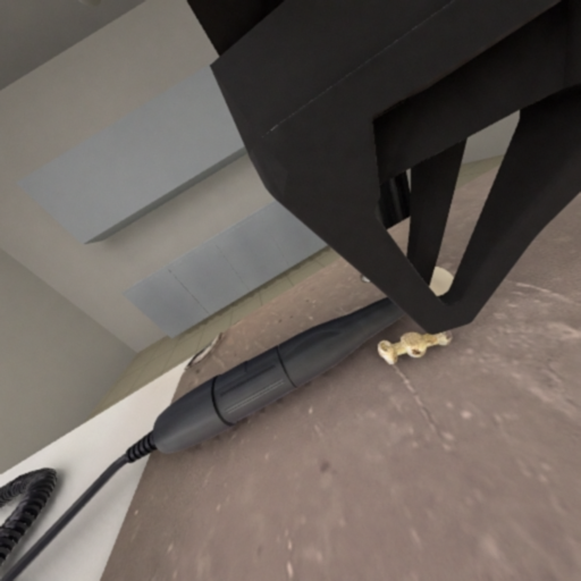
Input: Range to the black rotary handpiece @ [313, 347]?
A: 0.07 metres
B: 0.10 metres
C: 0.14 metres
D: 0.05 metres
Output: B
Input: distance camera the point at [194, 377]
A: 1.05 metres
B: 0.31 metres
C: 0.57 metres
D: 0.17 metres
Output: D
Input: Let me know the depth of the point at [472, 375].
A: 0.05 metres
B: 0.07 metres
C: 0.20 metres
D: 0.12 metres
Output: B
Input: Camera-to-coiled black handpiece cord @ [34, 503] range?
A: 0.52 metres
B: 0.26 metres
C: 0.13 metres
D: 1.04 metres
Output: C
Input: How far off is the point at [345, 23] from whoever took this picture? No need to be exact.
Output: 0.02 metres.
